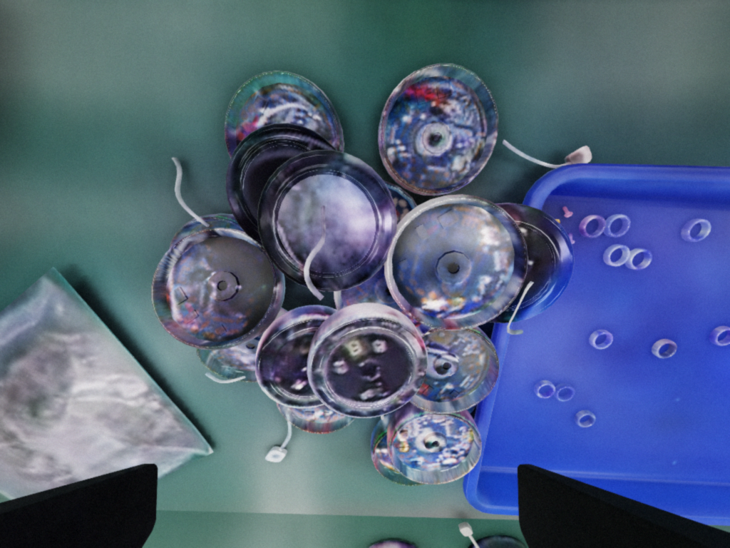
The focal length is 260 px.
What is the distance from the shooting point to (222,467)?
23.2cm

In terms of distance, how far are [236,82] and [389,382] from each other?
0.616 feet

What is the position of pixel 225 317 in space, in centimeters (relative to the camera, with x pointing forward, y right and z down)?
(13.8, -7.4, 2.3)

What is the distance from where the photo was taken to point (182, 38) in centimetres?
14.3

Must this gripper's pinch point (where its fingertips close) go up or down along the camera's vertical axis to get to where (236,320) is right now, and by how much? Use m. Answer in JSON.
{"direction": "up", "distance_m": 0.026}

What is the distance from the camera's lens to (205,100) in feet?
0.497

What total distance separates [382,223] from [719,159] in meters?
0.214

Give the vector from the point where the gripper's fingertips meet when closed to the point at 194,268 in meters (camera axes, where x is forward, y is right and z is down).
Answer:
(0.081, -0.085, -0.053)

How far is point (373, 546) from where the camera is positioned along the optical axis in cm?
26.1

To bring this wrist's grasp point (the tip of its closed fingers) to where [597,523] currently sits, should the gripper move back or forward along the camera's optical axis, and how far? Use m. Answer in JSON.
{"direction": "back", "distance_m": 0.020}

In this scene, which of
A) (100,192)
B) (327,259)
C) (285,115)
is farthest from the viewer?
(100,192)

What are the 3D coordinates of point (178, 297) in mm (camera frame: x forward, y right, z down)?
(137, -98, 12)

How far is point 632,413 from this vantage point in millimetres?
202

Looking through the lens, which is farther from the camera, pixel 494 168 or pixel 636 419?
pixel 636 419

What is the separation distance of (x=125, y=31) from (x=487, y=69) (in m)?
0.199

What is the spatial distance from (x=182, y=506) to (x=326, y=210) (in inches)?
12.61

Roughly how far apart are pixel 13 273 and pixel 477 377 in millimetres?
326

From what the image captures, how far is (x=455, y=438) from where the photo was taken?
0.182m

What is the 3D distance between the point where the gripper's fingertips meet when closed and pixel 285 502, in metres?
0.254

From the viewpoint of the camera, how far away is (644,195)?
153 millimetres

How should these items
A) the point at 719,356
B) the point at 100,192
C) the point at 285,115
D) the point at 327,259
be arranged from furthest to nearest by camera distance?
the point at 719,356 → the point at 100,192 → the point at 285,115 → the point at 327,259

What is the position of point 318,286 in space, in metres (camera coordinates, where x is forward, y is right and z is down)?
(0.125, -0.022, 0.006)

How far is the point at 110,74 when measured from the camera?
148 millimetres

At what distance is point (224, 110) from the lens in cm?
15.3

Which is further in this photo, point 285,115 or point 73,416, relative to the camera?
point 73,416

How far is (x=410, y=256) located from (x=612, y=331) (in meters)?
0.169

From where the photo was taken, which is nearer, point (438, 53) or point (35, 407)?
point (438, 53)
